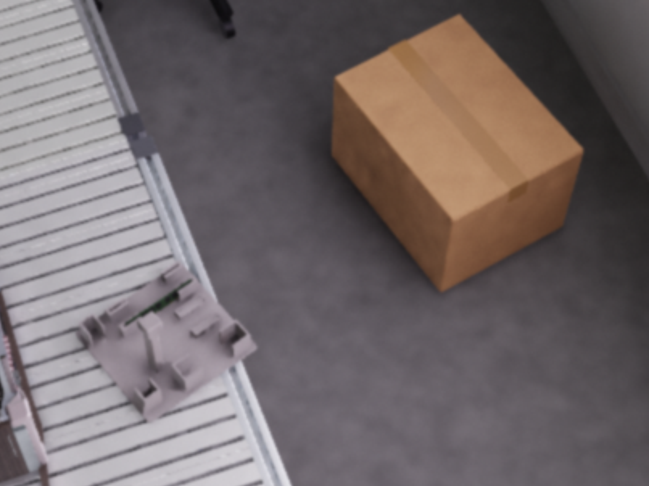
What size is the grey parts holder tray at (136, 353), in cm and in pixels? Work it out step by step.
Real size ≈ 21.9 cm
Edge pixels: (109, 376), (217, 301)
Size in the image = sqrt((217 - 109)^2 + (376 - 301)^2) = 131 px
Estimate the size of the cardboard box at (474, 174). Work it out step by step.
Real size ≈ 55.3 cm
Edge pixels: (379, 54), (530, 244)
Size in the image = sqrt((530 - 379)^2 + (244 - 54)^2) = 243 px
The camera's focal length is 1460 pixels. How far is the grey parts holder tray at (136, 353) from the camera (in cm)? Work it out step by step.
Depth = focal length * real size / size in the image = 1460 * 21.9 / 131 = 244.1 cm
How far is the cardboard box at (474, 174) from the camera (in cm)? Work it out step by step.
Depth = focal length * real size / size in the image = 1460 * 55.3 / 243 = 332.3 cm
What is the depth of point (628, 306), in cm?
325.6
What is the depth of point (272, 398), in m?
3.22
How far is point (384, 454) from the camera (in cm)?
312.8
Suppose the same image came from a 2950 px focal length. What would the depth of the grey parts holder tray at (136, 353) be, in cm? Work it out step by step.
Depth = focal length * real size / size in the image = 2950 * 21.9 / 131 = 493.2 cm
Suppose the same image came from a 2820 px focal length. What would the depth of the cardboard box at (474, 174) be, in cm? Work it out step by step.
Depth = focal length * real size / size in the image = 2820 * 55.3 / 243 = 641.8 cm
